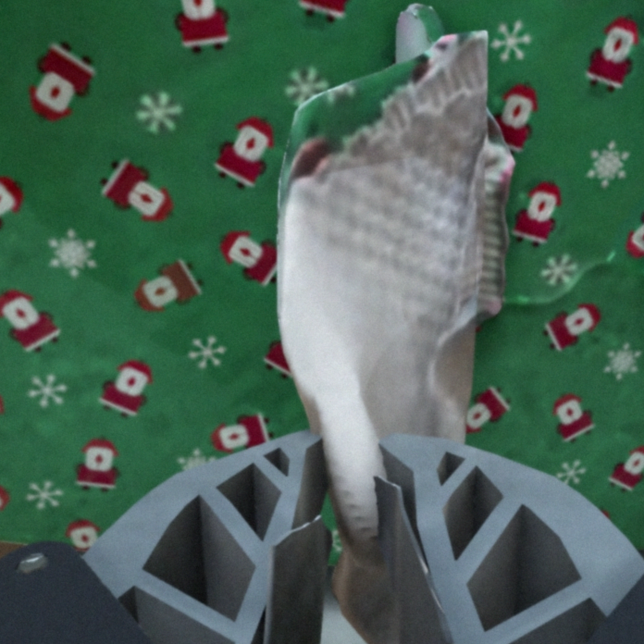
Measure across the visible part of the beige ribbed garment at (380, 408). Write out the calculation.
Real span ≈ 16.9 cm
Opposite edges: (364, 640), (408, 6)
Span in the image = sqrt((408 - 364)^2 + (640 - 6)^2) = 636 px
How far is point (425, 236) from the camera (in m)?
0.161
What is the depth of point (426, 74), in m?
0.151
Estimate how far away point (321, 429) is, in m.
0.112
